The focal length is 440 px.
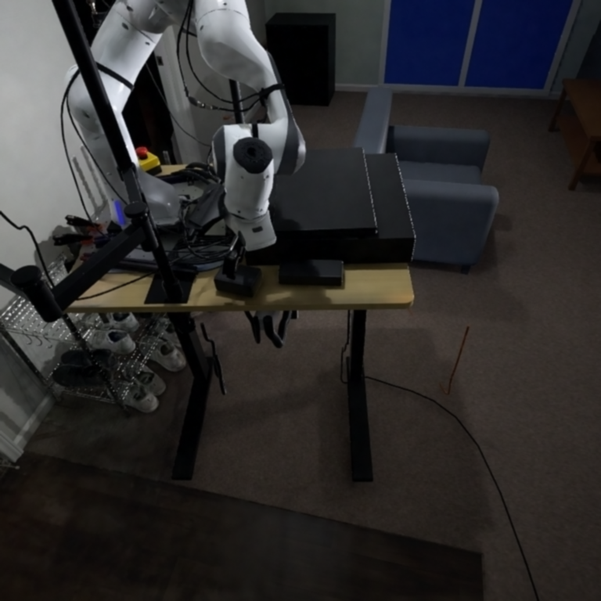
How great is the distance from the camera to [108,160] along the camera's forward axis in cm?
112.1

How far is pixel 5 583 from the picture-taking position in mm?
1631

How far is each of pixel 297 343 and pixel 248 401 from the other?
41.5 centimetres

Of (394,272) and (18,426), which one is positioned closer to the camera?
(394,272)

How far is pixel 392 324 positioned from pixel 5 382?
1.853 metres

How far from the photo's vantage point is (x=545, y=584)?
154.7 cm

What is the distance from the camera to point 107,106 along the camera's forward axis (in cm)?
74.6

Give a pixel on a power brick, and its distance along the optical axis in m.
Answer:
(322, 271), 1.087 m

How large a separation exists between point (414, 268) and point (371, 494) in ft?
4.638

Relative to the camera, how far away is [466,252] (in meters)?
2.500

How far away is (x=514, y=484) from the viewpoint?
5.864 ft

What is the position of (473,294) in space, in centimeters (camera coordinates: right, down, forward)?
(100.1, -3.4, 253.9)

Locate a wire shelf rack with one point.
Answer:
[112, 390]

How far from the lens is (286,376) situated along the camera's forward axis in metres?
2.202

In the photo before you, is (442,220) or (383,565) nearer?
(383,565)

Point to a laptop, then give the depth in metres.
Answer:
(307, 210), 1.139 metres

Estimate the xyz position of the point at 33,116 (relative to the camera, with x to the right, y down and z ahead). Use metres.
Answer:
(-1.115, -0.769, 1.835)

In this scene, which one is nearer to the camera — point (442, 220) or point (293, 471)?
point (293, 471)

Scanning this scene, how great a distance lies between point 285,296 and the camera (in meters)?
1.082

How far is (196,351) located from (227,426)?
37.8 cm
